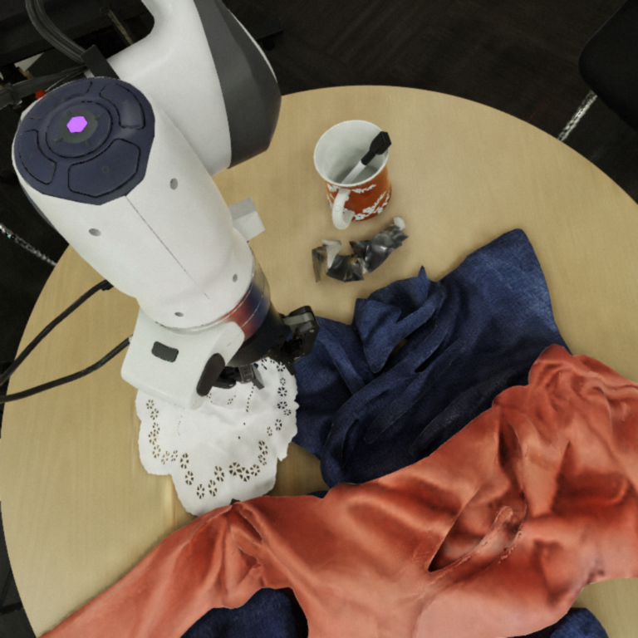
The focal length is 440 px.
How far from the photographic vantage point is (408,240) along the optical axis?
587 mm

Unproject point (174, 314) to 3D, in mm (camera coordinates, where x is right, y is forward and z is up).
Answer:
(-95, 290, 3)

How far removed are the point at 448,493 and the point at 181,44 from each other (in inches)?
16.23

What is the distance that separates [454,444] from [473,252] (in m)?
0.243

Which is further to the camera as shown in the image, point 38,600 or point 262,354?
point 38,600

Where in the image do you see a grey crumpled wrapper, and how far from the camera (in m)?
(332, 267), 0.593 m

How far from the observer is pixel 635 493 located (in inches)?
14.22

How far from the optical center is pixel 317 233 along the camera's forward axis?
617 mm

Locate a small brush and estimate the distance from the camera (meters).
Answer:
(383,140), 0.513 meters

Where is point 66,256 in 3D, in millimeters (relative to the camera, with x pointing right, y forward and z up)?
(-395, 693, 98)

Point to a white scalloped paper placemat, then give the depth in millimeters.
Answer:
(216,444), 546 millimeters

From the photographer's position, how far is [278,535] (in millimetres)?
447

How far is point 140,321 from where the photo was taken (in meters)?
0.326

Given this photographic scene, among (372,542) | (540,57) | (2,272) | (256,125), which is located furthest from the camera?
(2,272)

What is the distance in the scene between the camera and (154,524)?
0.552 m

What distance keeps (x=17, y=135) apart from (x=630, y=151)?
1.566 m

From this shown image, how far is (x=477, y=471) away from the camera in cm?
41.4

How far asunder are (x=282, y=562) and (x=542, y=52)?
5.506 ft

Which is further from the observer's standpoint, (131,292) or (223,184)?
(223,184)

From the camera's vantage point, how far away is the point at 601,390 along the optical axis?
16.23 inches
